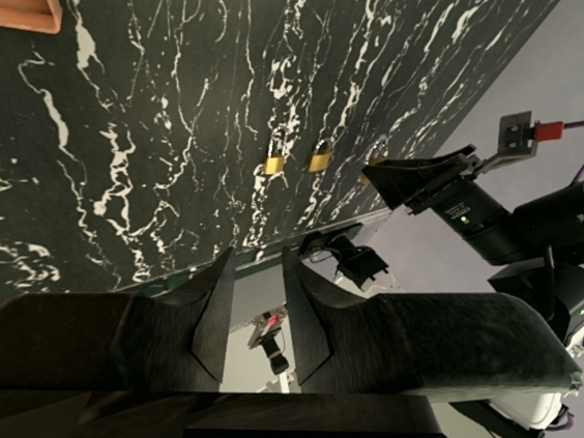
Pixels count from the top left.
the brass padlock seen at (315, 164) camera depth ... 0.40 meters
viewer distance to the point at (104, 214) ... 0.24 meters
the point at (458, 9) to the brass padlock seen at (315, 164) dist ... 0.27 meters
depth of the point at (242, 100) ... 0.26 meters
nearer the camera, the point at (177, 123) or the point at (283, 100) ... the point at (177, 123)
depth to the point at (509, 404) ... 0.40 meters
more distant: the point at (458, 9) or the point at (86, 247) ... the point at (458, 9)
